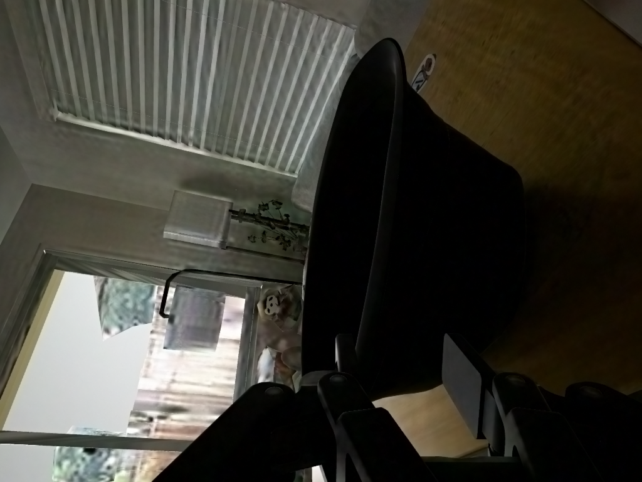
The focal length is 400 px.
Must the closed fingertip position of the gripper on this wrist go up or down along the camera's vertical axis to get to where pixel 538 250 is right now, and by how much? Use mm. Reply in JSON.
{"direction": "up", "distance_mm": 40}

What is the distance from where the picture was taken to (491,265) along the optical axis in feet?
0.84

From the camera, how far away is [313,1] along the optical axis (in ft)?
4.72

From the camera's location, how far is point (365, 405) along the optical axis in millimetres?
103

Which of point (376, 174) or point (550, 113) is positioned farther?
point (376, 174)

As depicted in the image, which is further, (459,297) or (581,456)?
(459,297)

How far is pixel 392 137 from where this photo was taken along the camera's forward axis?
19.9cm

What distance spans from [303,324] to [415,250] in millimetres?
184

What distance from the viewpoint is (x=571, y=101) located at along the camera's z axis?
0.905ft

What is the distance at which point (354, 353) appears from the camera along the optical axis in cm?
14.1

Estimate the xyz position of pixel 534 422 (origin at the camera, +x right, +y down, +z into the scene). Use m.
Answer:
(0.047, 0.040, 0.090)

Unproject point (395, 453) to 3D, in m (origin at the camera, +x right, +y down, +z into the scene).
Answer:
(0.015, 0.042, 0.079)

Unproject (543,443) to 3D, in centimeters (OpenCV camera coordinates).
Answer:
(4.5, 4.1, 8.3)

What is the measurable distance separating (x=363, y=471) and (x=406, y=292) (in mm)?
163

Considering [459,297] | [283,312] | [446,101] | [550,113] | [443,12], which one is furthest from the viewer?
[283,312]

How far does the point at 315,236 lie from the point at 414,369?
0.16 meters

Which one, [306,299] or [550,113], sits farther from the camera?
[306,299]

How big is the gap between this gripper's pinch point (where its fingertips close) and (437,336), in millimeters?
105

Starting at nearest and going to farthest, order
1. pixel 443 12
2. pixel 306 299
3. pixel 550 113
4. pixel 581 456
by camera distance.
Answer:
pixel 581 456 < pixel 550 113 < pixel 306 299 < pixel 443 12

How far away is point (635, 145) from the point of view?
0.23 m

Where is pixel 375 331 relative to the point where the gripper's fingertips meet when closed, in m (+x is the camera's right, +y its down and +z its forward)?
(-0.004, -0.002, 0.033)

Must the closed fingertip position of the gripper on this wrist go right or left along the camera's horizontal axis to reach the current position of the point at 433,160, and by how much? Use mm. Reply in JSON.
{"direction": "right", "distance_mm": 32}

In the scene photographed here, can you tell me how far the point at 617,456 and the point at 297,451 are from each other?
0.09 m

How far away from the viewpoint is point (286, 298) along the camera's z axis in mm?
2083

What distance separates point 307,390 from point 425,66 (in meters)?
0.48

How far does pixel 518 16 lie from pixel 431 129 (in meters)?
0.20

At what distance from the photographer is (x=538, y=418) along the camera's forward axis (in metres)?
0.09
